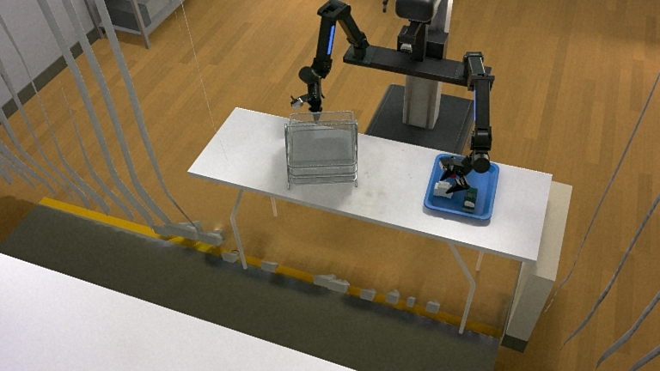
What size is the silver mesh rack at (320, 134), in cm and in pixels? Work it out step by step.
Real size ≈ 26.9 cm
Edge pixels: (286, 151), (357, 148)
Size in pixels = √((357 − 286)² + (151 − 148)²) = 71 px
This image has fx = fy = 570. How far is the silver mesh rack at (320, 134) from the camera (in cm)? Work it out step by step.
Depth = focal length × real size ÷ size in pixels = 570 × 26.9 ÷ 71 = 216.0 cm
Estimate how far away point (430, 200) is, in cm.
219.4
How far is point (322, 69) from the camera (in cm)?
242.7
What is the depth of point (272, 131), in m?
2.51
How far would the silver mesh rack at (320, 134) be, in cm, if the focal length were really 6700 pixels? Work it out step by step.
Depth = focal length × real size ÷ size in pixels = 6700 × 26.9 ÷ 71 = 2538.5 cm
